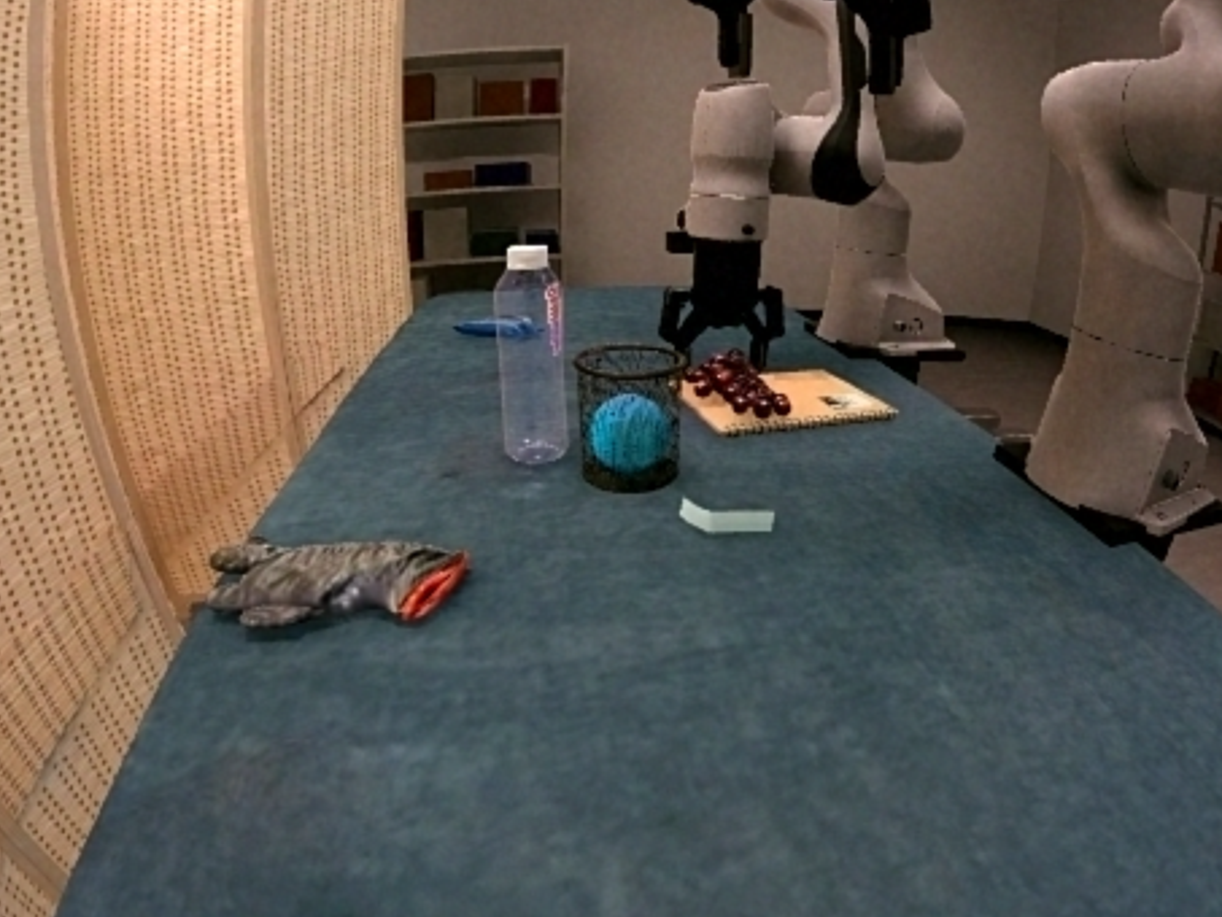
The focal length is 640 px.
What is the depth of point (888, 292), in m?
0.846
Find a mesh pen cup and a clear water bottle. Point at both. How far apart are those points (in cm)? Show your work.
Mesh pen cup: at (646, 481), depth ≈ 48.5 cm
Clear water bottle: at (546, 424), depth ≈ 51.3 cm
Offset in the image plane ≈ 9.5 cm
Depth offset = 51.3 − 48.5 = 2.8 cm
Distance = √(offset in the image plane² + depth offset²) = √(9.5² + 2.8²) = 9.9 cm
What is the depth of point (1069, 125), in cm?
41.0
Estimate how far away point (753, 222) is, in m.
0.626
